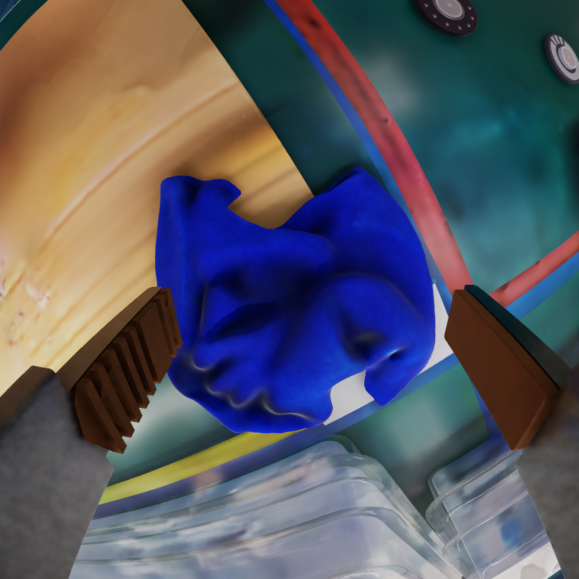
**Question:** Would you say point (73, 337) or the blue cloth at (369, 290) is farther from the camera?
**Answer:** point (73, 337)

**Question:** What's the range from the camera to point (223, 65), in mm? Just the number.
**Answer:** 122

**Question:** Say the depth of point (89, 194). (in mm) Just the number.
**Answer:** 135

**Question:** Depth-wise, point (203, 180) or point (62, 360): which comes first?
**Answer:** point (203, 180)

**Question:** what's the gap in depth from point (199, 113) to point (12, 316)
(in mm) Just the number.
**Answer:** 22

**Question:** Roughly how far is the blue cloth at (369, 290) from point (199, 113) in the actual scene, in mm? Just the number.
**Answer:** 116

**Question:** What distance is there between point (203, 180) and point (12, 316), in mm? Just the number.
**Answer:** 168

